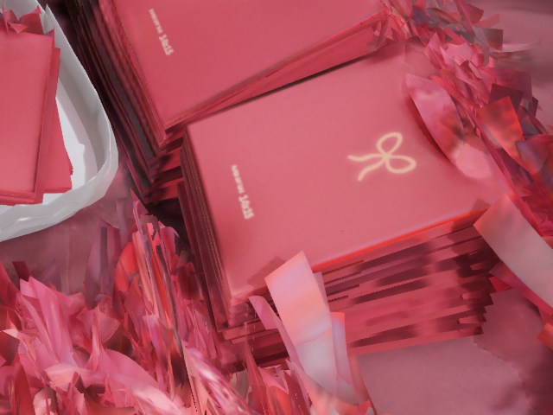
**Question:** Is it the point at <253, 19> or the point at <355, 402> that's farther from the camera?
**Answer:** the point at <253, 19>

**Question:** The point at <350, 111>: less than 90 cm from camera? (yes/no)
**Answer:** yes

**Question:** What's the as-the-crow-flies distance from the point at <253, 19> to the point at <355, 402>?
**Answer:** 24.8 cm

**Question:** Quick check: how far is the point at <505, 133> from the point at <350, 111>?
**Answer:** 9.4 cm

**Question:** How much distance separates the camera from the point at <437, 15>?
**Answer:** 79.9 cm

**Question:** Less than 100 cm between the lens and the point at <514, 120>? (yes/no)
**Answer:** yes

